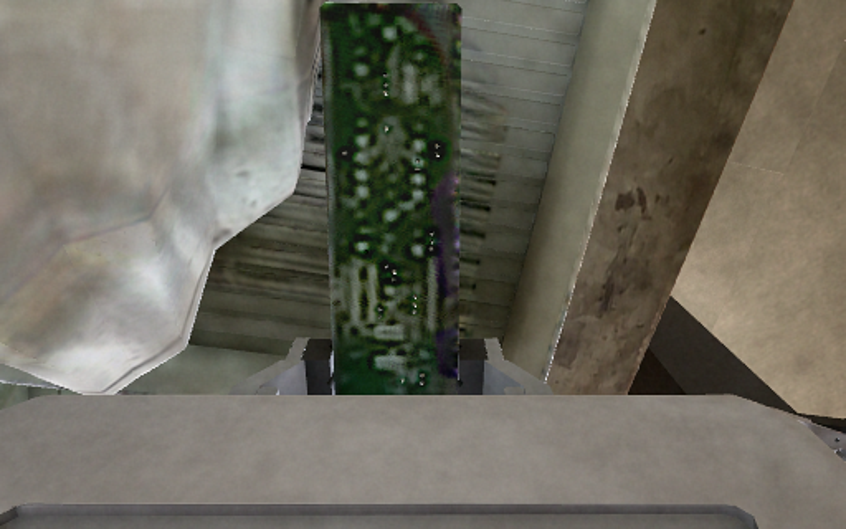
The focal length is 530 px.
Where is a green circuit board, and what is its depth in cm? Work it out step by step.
Pixel: (389, 265)
Endpoints: (327, 198), (458, 198)
Apparent size = 458 - 327 = 131 px
Actual size ≈ 4.2 cm
Distance = focal length · actual size / apparent size = 530 · 4.2 / 131 = 17.0 cm
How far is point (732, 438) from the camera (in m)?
0.120
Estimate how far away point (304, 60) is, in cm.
18.2
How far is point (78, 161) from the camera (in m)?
0.120
